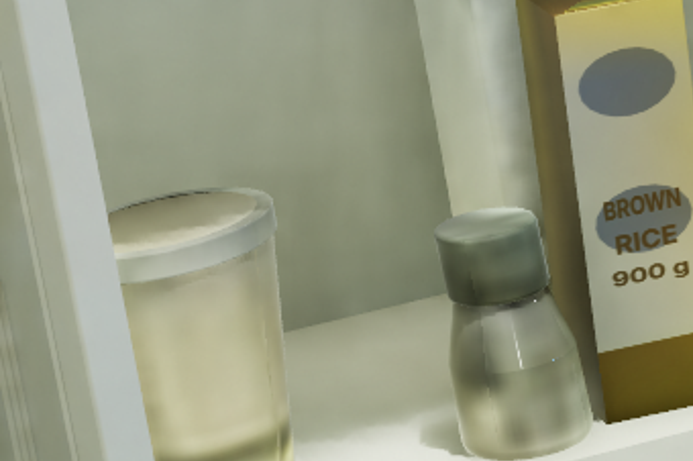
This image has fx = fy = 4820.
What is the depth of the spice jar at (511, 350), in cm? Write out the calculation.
Physical size ~ 9.0 cm
Edge pixels: (483, 210), (533, 458)
Size in pixels = sqrt((533 - 483)**2 + (458 - 210)**2) = 253 px
Depth = focal length * physical size / size in pixels = 4820 * 9.0 / 253 = 171.5 cm
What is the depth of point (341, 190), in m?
1.900
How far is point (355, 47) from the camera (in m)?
1.890
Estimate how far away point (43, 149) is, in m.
1.184
